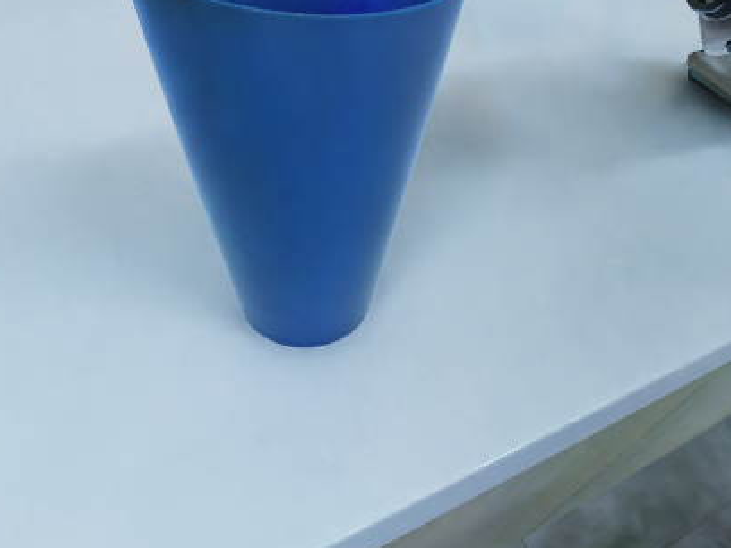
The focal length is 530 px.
- the blue cup at pixel [344, 79] / pixel [180, 6] distance (centimeters): 3.6
- pixel [667, 52]/pixel [13, 396] farther from lens: pixel [667, 52]
- pixel [436, 154] camera range (centimeters): 32.1
- farther from camera (the blue cup at pixel [344, 79] vs pixel [396, 491]): pixel [396, 491]
- distance between pixel [396, 491] and pixel [269, 428] (centimeters): 5.2
